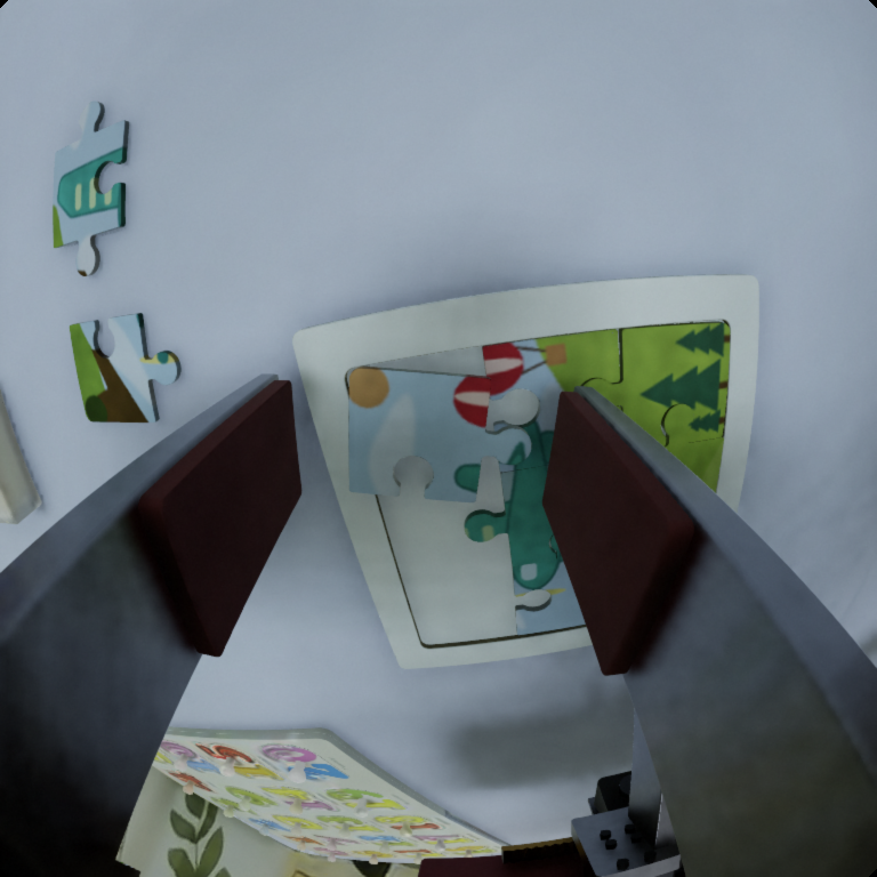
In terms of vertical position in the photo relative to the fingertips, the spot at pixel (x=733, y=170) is further up.
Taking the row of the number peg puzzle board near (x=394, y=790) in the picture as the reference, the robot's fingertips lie above it.
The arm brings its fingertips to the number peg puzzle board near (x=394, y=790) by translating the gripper 21 millimetres left, 209 millimetres down and 11 millimetres forward.
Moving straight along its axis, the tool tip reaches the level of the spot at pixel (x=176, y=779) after 14 millimetres.
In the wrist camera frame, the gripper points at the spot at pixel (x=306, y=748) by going down.
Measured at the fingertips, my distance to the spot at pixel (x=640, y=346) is 50 millimetres.
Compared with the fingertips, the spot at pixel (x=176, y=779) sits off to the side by 203 millimetres left.
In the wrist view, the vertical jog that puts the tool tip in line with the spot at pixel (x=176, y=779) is 297 millimetres down.
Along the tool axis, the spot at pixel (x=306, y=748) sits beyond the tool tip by 12 millimetres.
